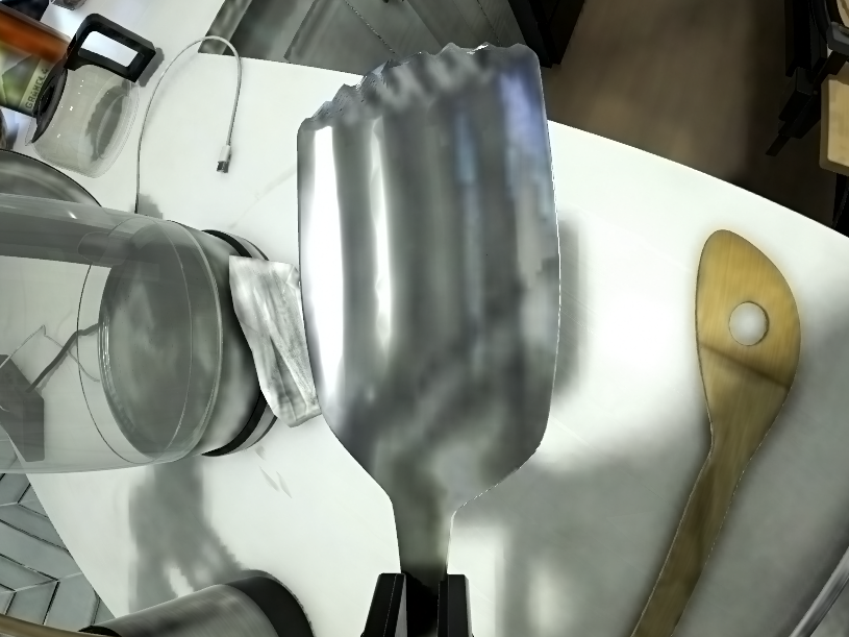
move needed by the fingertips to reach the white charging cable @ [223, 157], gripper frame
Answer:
16.9 centimetres left, 17.7 centimetres up, 22.4 centimetres forward.
